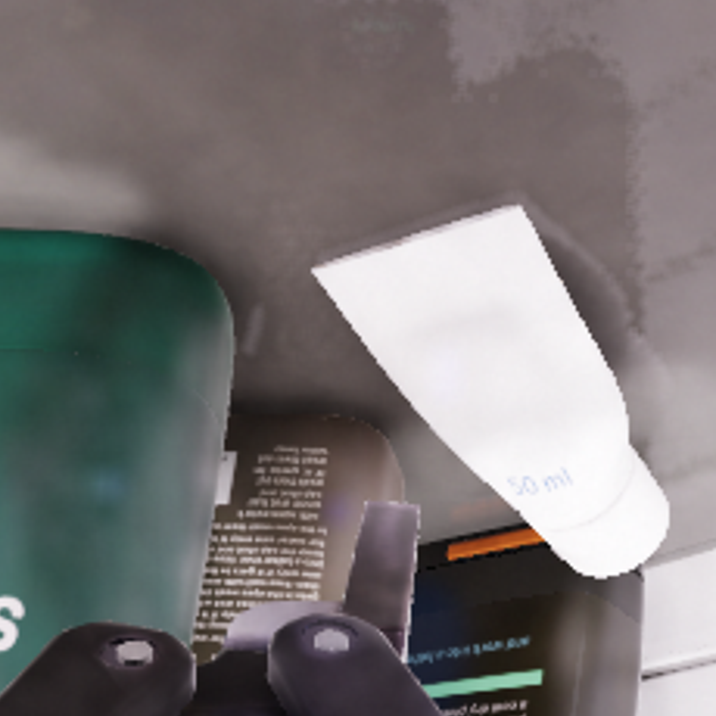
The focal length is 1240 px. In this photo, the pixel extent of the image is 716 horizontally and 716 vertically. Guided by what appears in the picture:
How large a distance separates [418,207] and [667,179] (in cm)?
4.3

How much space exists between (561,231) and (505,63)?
40mm

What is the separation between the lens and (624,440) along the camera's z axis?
0.251 metres

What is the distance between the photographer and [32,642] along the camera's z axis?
0.195 metres

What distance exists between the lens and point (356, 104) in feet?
0.667

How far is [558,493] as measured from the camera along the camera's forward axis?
25.4cm

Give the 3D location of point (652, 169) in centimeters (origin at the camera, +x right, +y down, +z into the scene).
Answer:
(4.8, -3.0, 20.6)

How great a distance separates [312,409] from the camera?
288 millimetres

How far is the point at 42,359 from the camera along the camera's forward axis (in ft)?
0.731

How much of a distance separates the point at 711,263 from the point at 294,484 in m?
0.102

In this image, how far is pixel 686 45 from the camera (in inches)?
7.25

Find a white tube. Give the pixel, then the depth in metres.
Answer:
(555,415), 0.244 metres

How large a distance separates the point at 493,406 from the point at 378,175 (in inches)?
2.20

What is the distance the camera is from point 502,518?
0.324 m

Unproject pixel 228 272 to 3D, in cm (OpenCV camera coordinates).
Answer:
(-2.5, -1.6, 24.6)
